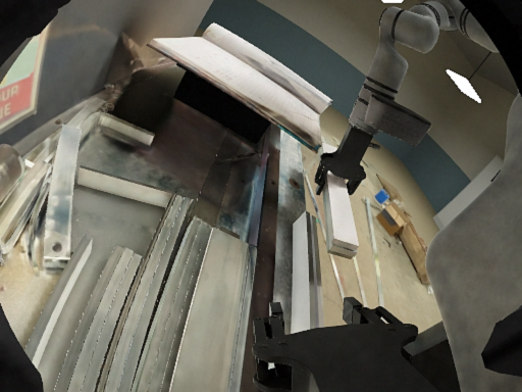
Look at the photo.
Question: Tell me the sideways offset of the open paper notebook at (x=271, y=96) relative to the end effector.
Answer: 1.0 centimetres left.

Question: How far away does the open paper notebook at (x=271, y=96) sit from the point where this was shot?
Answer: 45.7 centimetres.

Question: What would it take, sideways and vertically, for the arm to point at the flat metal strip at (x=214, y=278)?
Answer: 8.3 centimetres left; 0.5 centimetres up.

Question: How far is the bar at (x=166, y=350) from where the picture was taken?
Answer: 20.1 centimetres.

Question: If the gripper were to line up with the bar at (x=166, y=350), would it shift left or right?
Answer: Left.

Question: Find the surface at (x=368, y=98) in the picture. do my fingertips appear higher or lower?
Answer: Lower.

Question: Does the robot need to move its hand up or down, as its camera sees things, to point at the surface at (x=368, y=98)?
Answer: Up.

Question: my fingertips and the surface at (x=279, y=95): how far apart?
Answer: 41.3 centimetres.

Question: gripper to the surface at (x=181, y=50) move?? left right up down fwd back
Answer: 16.0 centimetres left; 33.0 centimetres up; 19.2 centimetres forward.

